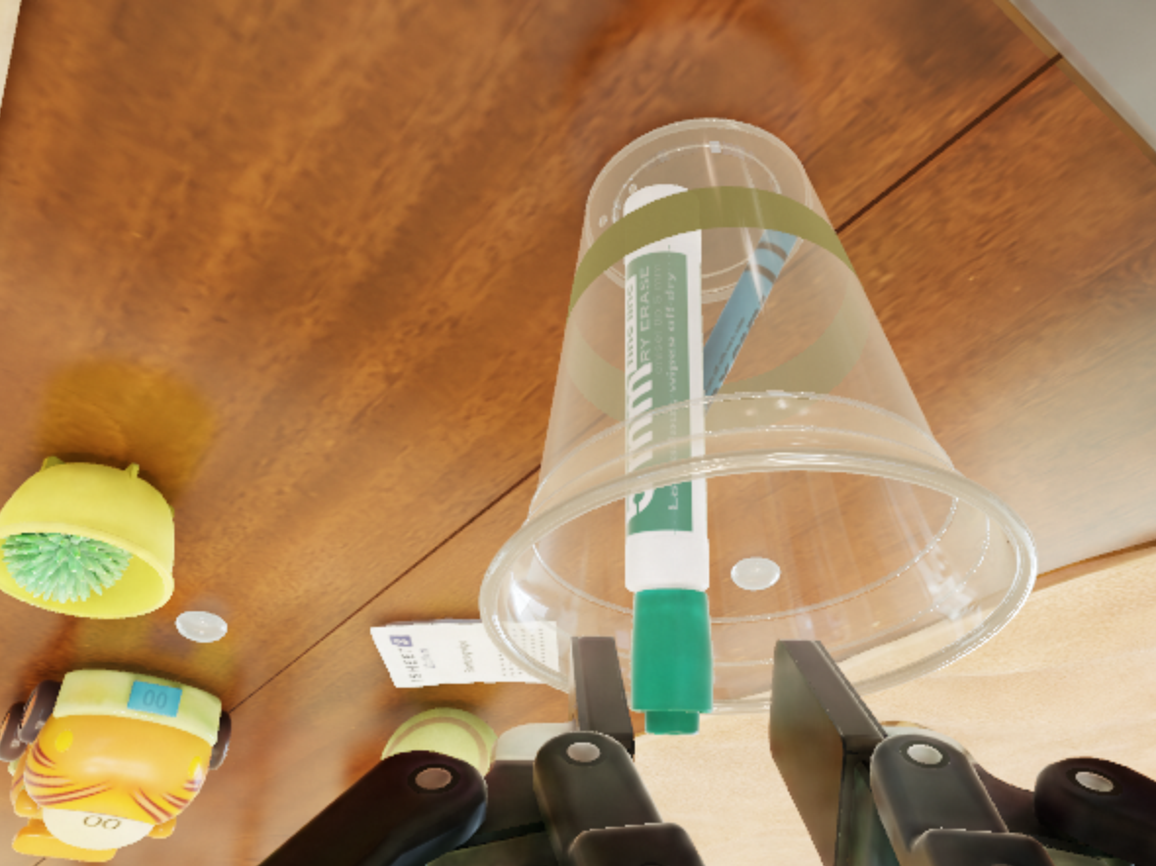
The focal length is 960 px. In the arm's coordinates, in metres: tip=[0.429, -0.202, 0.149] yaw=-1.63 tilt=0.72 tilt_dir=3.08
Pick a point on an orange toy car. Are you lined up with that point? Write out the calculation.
Orange toy car: at (77, 765)
Spot straight below the gripper: (666, 411)
Error right in the image ≈ -0.224 m
Error up in the image ≈ -0.271 m
Image right, in the arm's axes = (cos(yaw), sin(yaw)) = (cos(-1.63), sin(-1.63)) = (-0.059, -0.998)
Image up, in the arm's axes = (-sin(yaw), cos(yaw)) = (0.998, -0.059)
Move = error right × image right + error up × image up = -0.224 × (-0.059, -0.998) + (-0.271) × (0.998, -0.059) = (-0.257, 0.240) m
New position = tip + move = (0.429, -0.202) + (-0.257, 0.240) = (0.172, 0.038) m
Length of the move = √((-0.257)² + 0.240²) = 0.352 m
Lined up (within 0.02 m)? 0.352 ≥ 0.02, so no
